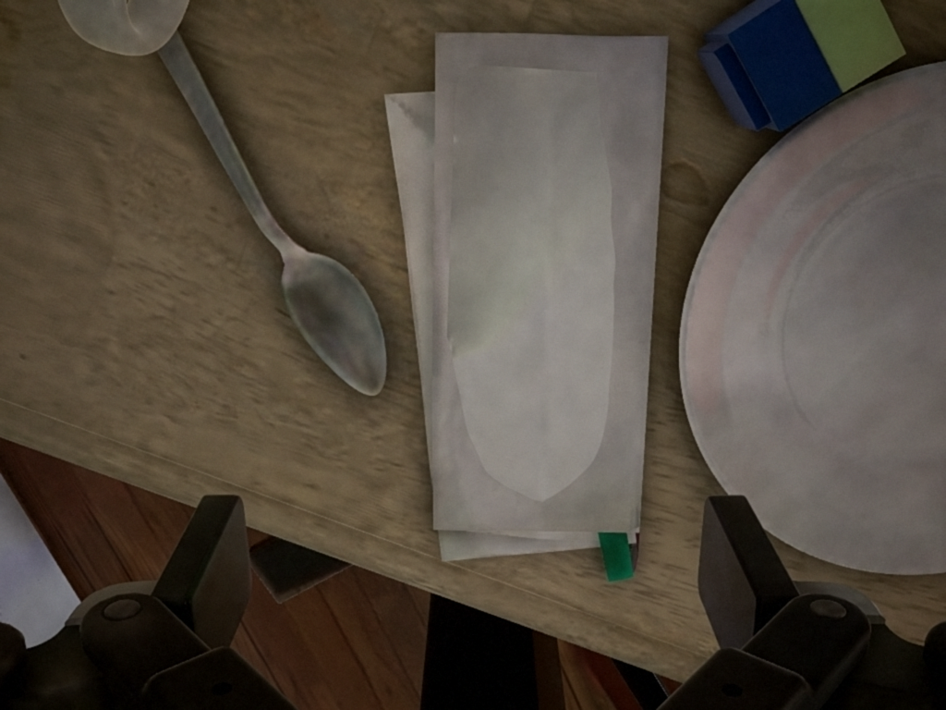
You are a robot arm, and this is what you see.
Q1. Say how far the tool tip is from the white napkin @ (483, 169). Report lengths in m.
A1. 0.145 m

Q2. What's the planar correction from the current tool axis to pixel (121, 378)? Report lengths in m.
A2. 0.121 m left, 0.021 m down

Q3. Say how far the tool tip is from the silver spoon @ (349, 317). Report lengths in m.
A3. 0.144 m

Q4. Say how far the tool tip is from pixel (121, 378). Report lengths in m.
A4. 0.186 m

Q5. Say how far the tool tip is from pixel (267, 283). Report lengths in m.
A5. 0.157 m

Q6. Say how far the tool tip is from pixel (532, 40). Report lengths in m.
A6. 0.165 m

